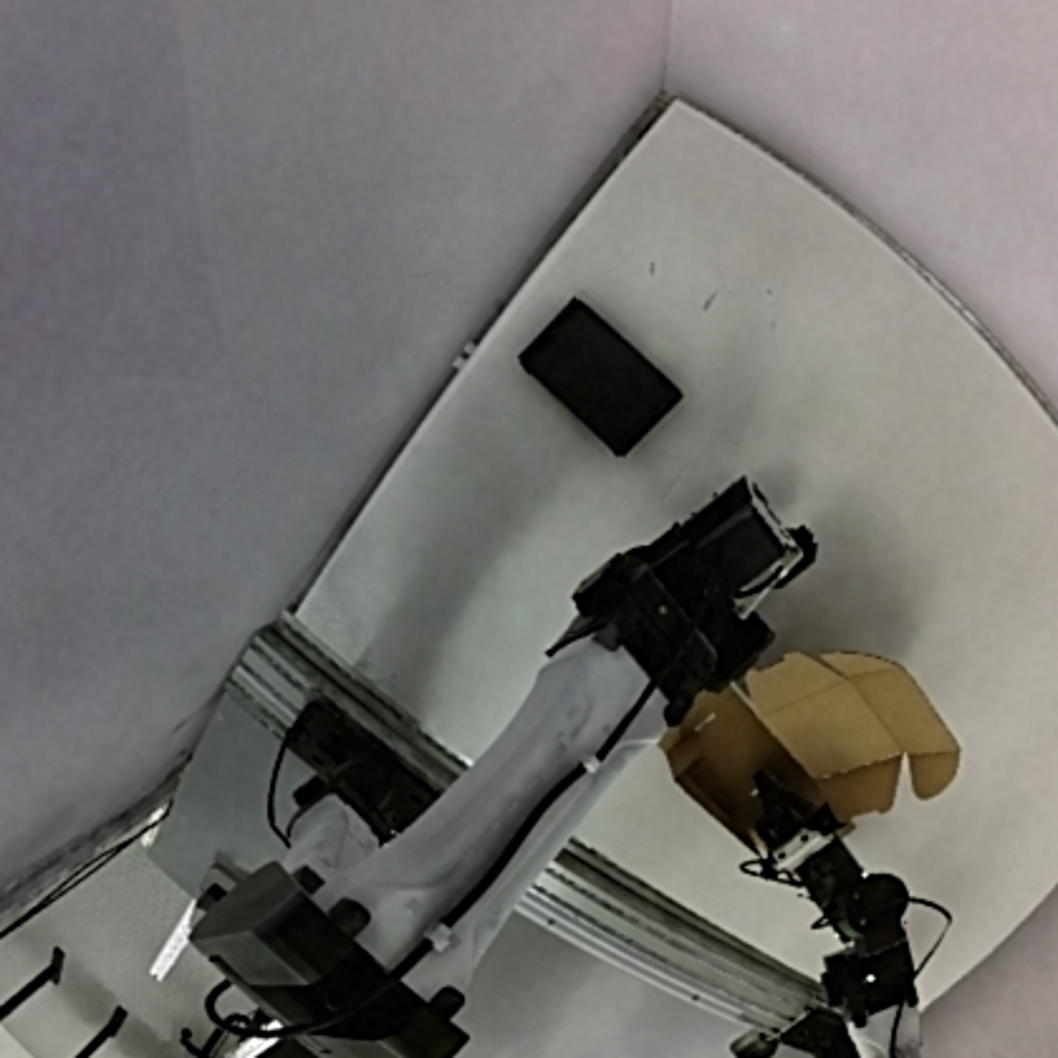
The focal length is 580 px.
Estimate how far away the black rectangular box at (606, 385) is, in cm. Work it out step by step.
True span ≈ 13.2 cm
Edges: (546, 325), (651, 430)
Span in pixels = √((651 - 546)² + (430 - 325)²) = 148 px
Distance from the camera = focal length · true span / span in pixels = 580 · 13.2 / 148 = 51.7 cm
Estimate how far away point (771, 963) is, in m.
0.559
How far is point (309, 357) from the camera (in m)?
0.335
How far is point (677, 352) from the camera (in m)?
0.498
